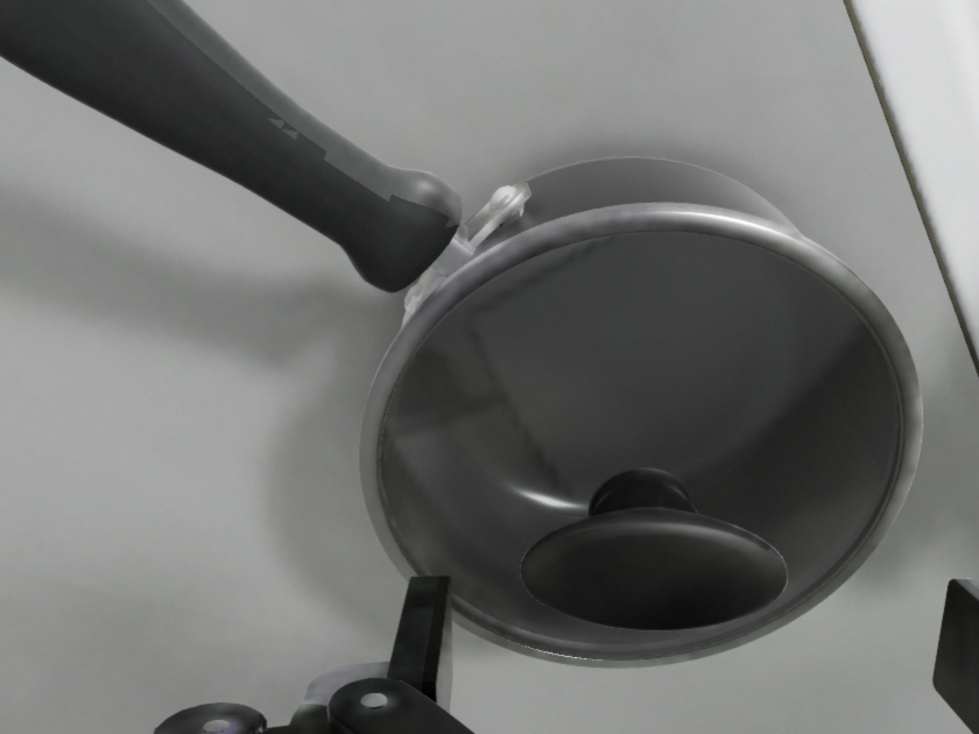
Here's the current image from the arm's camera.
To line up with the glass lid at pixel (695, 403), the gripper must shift right.
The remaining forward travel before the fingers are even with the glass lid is 62 mm.
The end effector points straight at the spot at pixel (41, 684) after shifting 252 mm to the left and 153 mm down.
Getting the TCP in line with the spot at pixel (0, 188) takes 196 mm to the left and 75 mm up.
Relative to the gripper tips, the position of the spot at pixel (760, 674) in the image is lower.
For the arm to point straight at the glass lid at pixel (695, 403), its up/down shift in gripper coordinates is 23 mm up.
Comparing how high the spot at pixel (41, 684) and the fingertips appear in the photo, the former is lower.
